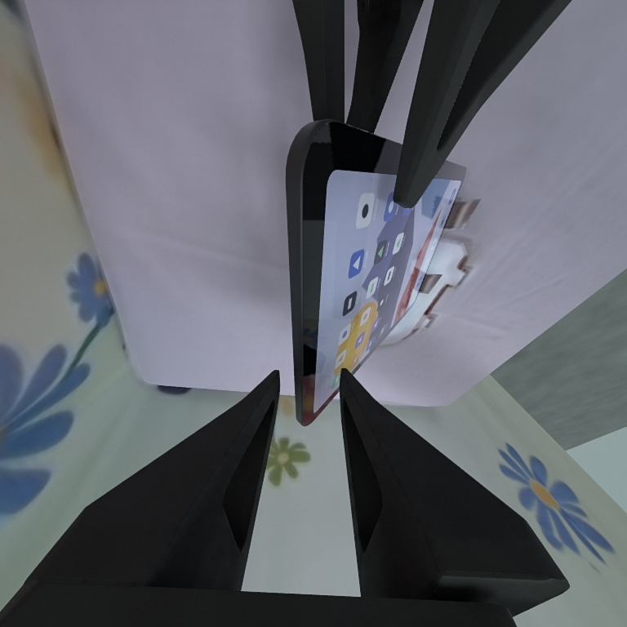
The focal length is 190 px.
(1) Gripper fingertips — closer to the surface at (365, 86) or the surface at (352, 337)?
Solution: the surface at (352, 337)
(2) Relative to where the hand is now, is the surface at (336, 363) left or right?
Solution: right
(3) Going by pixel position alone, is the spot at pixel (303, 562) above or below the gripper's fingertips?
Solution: below
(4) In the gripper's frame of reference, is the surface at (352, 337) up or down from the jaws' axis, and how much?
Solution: 0.7 inches up
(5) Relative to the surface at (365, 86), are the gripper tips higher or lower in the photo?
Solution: lower
